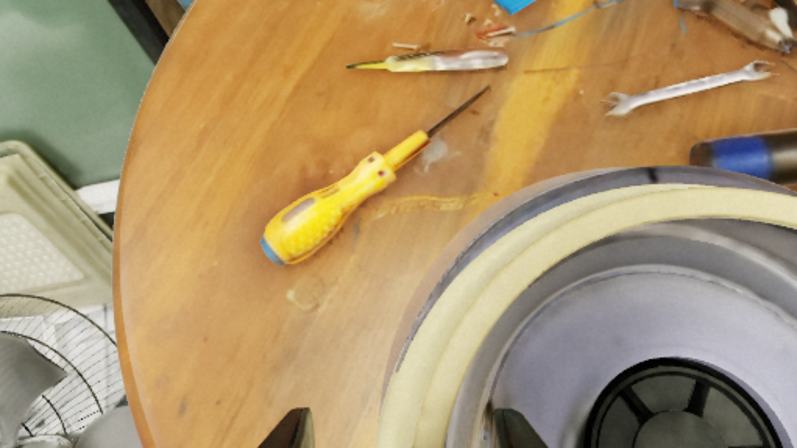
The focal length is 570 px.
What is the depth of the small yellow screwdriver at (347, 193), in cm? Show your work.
True size ≈ 16.4 cm
Edges: (266, 255), (491, 86)
Size in the image = sqrt((491 - 266)^2 + (255 - 86)^2) = 281 px
Distance from the camera = focal length * true size / size in the image = 570 * 16.4 / 281 = 33.3 cm
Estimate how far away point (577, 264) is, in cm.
13.3
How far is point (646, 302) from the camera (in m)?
0.14
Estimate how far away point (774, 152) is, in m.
0.28
